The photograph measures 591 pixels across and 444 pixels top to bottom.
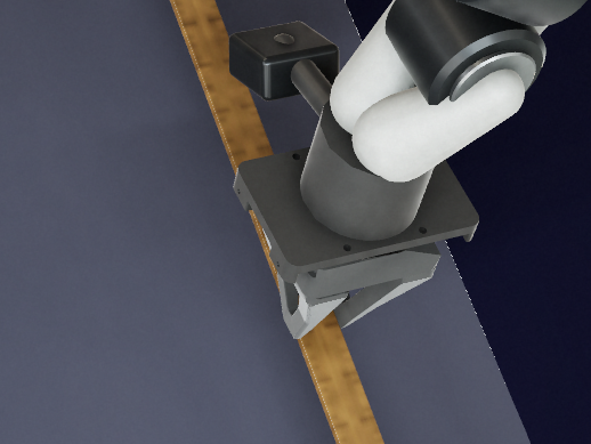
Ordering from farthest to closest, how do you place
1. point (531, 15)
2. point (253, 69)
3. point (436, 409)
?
point (436, 409)
point (253, 69)
point (531, 15)

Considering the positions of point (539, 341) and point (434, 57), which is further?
point (539, 341)

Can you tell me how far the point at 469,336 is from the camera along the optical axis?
1.327 meters

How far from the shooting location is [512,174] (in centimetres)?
138.1

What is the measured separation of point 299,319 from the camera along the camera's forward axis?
1.208 m

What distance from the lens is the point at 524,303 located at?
1.347m

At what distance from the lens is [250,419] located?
1265 mm

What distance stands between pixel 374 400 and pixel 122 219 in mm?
161

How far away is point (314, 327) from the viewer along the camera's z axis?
123.6cm

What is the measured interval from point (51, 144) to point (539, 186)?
0.278m

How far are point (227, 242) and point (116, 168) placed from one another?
70 mm

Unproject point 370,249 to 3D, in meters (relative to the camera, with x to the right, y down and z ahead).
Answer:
(0.034, 0.013, 1.144)

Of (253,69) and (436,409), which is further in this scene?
(436,409)

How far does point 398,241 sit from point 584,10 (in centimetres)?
35.2

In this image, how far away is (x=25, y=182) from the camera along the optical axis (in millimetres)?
1281

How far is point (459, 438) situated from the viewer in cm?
129.9

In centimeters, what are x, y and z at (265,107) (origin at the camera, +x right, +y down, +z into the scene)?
(-1.6, -6.2, 134.6)

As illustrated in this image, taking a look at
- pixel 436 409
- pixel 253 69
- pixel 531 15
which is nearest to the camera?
pixel 531 15

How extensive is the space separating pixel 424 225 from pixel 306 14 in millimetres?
256

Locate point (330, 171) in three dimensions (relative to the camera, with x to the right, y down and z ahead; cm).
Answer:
(1.6, -2.3, 112.5)

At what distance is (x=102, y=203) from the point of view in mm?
1290

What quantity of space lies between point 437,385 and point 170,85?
215 millimetres

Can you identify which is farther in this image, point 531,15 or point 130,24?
point 130,24
